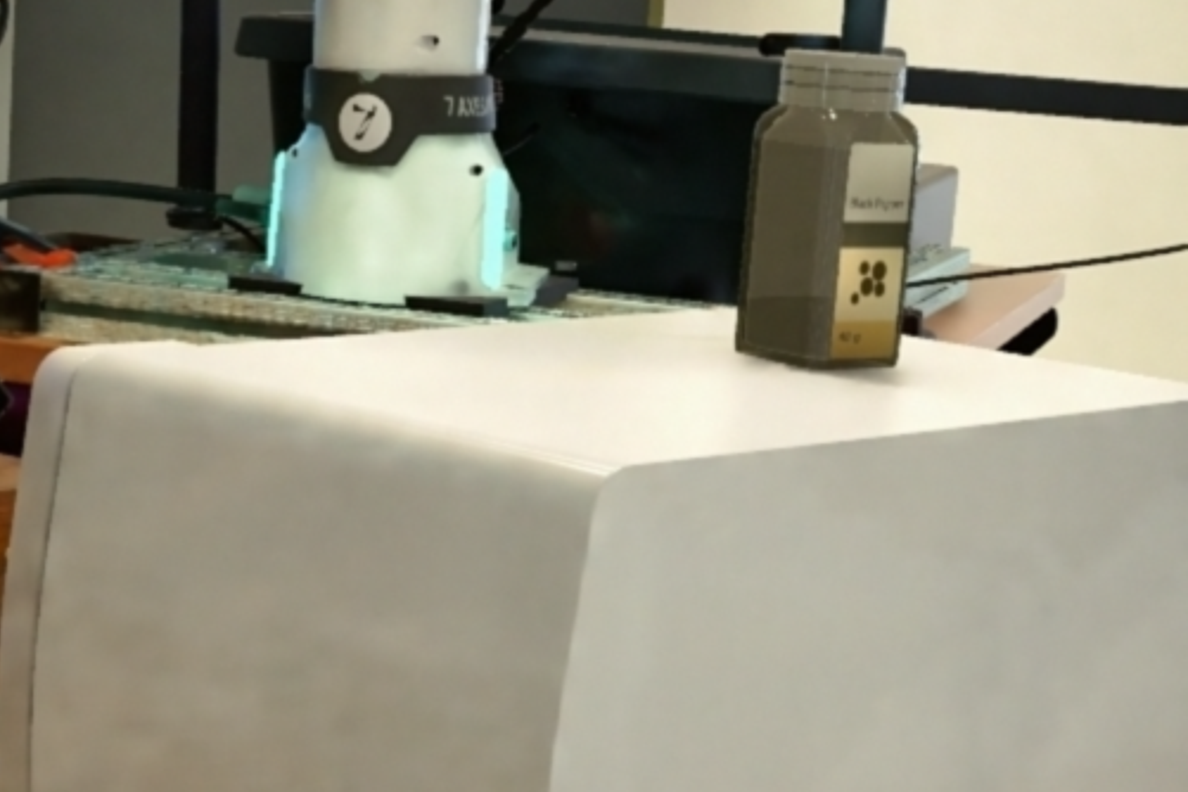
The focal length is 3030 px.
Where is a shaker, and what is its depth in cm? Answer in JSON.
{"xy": [838, 167], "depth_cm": 98.9}
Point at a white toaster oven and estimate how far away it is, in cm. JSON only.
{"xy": [748, 731], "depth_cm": 85.4}
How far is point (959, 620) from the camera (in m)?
0.924
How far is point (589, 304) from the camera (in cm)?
202.1
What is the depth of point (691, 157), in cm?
202.1
